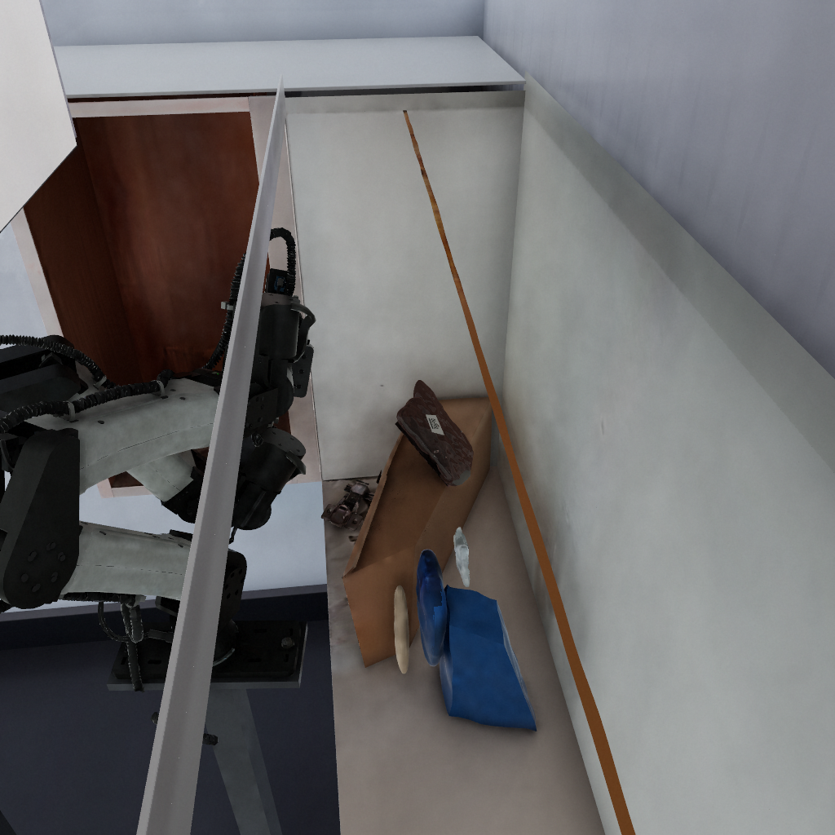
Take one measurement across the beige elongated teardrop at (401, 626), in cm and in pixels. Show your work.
True span ≈ 10.1 cm
Edges: (401, 586), (401, 671)
Span in the image = 671 − 586 = 85 px
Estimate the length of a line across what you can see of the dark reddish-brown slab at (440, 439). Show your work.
True span ≈ 12.5 cm
Edges: (408, 401), (470, 475)
Span in the image = √((470 − 408)² + (475 − 401)²) = 97 px
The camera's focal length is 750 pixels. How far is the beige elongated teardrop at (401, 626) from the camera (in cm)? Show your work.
Depth = focal length × true span ÷ span in the image = 750 × 10.1 ÷ 85 = 89.1 cm
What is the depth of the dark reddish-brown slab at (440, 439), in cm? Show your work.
Depth = focal length × true span ÷ span in the image = 750 × 12.5 ÷ 97 = 96.6 cm
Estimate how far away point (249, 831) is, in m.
1.05
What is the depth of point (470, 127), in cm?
89.0
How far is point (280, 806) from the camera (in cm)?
143.9
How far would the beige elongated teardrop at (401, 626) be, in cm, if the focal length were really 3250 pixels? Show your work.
Depth = focal length × true span ÷ span in the image = 3250 × 10.1 ÷ 85 = 386.2 cm
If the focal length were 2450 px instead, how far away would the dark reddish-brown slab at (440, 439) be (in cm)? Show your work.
Depth = focal length × true span ÷ span in the image = 2450 × 12.5 ÷ 97 = 315.7 cm
